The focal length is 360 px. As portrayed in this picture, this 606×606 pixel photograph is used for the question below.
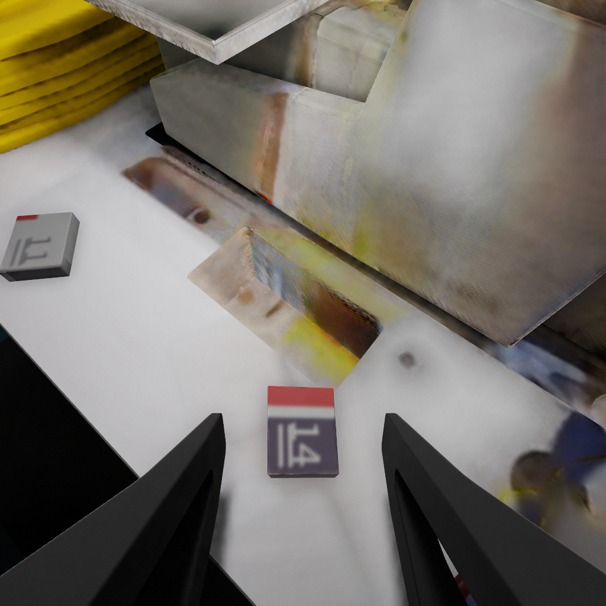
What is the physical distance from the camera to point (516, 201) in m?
0.101

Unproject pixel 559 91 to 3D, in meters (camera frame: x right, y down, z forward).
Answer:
(0.059, -0.049, 0.084)

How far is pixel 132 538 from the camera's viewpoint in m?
0.053

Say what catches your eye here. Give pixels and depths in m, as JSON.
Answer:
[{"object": "small grey block", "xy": [40, 236], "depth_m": 0.165}]

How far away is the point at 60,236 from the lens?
166 millimetres

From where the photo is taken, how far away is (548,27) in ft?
0.266

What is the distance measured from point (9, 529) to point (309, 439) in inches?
25.19

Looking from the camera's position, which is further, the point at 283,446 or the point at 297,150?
the point at 297,150

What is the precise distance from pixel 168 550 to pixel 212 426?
2.8 cm

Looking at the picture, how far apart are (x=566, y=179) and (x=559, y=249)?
0.065 feet

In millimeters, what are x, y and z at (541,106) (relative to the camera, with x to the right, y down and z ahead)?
(57, -47, 87)

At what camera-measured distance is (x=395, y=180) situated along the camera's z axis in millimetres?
119

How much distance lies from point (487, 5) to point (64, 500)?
0.973 meters

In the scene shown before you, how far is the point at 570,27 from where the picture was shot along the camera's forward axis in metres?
0.079

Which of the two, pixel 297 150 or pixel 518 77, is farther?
pixel 297 150

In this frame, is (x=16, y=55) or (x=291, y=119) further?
(x=16, y=55)

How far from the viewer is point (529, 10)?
82 mm

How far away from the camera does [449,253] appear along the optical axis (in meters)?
0.127
